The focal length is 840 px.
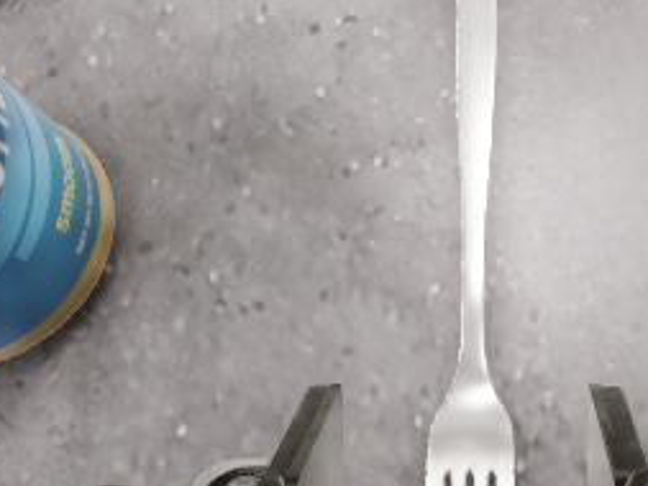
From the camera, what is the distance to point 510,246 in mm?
242

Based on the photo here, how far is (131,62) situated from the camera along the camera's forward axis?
283 mm

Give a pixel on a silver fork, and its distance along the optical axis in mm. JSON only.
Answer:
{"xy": [459, 431], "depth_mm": 227}

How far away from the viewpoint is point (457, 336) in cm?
23.8

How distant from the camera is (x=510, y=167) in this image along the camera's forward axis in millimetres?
248

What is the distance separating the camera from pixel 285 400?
243 mm

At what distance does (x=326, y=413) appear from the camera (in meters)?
0.167

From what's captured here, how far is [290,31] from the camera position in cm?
27.5

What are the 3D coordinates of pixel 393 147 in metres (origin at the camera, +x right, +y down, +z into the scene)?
(0.022, -0.030, 0.258)

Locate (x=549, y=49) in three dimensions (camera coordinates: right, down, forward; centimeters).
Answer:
(7.2, -6.2, 25.6)

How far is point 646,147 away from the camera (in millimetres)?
242

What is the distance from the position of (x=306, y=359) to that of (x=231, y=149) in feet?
0.227
